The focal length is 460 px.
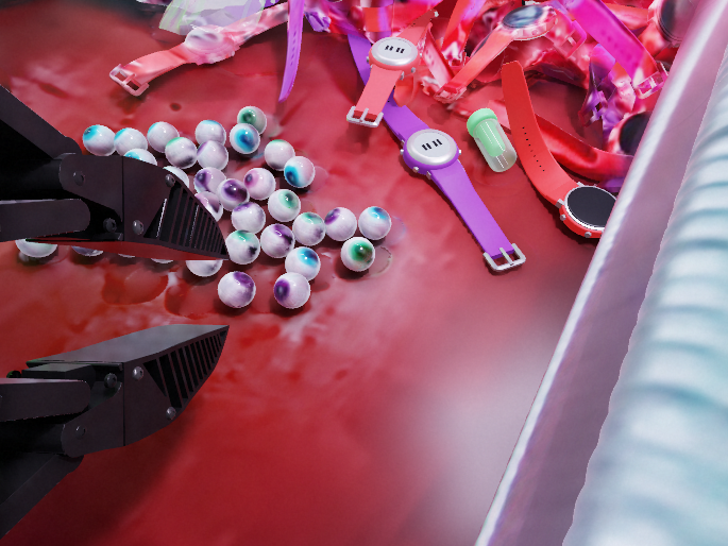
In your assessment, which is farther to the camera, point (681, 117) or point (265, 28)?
point (265, 28)

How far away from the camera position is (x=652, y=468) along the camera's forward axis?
6.2 cm

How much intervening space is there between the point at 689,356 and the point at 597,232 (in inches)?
8.35

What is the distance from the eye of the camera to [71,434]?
4.12 inches

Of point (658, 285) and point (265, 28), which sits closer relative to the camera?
point (658, 285)

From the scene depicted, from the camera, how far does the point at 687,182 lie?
0.323 ft

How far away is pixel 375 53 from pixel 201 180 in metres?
0.148

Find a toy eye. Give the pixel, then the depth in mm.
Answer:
[238, 286], 230 mm

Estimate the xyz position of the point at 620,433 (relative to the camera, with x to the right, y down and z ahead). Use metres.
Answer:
(0.039, 0.025, 0.069)

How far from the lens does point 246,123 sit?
11.54 inches

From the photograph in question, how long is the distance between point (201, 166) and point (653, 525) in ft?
0.931

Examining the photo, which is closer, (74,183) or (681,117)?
(74,183)

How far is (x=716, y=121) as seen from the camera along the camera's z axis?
4.10 inches

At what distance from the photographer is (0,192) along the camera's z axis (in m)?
0.106

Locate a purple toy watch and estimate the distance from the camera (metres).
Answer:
(428, 152), 0.291 metres

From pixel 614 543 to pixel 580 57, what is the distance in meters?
0.361

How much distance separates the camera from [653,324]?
78 mm

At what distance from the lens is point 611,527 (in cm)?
6.0

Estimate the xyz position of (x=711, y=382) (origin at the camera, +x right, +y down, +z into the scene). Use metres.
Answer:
(0.051, 0.016, 0.067)
